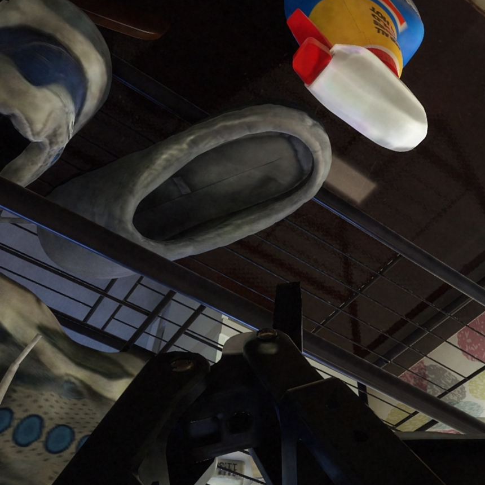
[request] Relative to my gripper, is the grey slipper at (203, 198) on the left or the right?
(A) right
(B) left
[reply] (B) left
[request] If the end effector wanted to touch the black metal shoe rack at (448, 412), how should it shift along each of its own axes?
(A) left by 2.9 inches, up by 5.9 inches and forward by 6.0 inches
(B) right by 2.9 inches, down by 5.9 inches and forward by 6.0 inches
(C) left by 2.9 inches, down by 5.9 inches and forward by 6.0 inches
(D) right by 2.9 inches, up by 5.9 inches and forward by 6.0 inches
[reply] (B) right by 2.9 inches, down by 5.9 inches and forward by 6.0 inches
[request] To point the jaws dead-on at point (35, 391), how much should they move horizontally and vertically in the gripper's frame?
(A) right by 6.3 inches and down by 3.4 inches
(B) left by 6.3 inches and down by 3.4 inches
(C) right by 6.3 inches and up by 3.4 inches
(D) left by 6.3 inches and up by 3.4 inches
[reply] (B) left by 6.3 inches and down by 3.4 inches
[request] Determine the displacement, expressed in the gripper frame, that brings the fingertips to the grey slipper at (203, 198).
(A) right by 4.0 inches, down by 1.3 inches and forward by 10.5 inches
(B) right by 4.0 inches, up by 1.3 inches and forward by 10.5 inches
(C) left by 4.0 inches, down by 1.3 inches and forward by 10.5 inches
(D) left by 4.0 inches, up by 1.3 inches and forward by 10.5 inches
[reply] (C) left by 4.0 inches, down by 1.3 inches and forward by 10.5 inches
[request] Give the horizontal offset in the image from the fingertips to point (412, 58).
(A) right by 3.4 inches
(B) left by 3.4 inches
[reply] (A) right by 3.4 inches
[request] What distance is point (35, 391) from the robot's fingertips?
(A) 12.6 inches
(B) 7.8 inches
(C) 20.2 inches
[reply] (B) 7.8 inches
